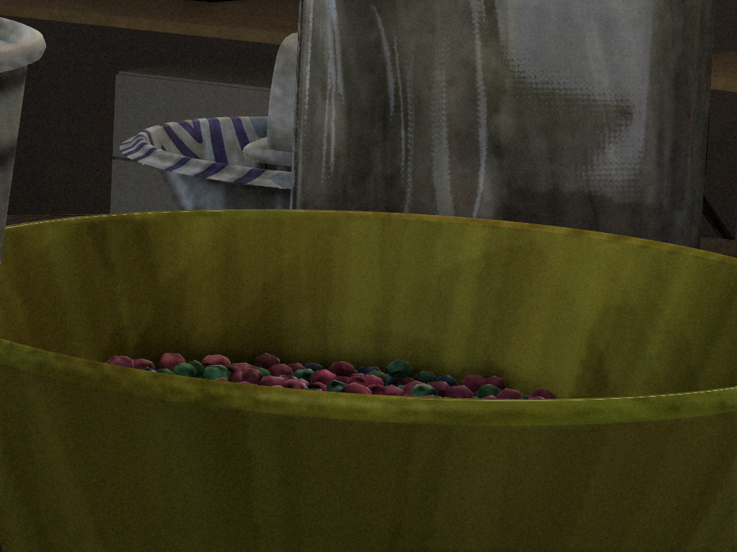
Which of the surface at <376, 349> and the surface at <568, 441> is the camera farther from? surface at <376, 349>
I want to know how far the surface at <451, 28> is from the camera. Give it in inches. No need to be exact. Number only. 26
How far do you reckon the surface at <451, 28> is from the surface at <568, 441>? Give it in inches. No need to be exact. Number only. 10
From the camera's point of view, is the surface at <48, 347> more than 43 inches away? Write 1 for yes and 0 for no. 0
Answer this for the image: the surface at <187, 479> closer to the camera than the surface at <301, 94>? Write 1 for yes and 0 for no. 1
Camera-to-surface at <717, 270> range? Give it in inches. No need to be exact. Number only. 21
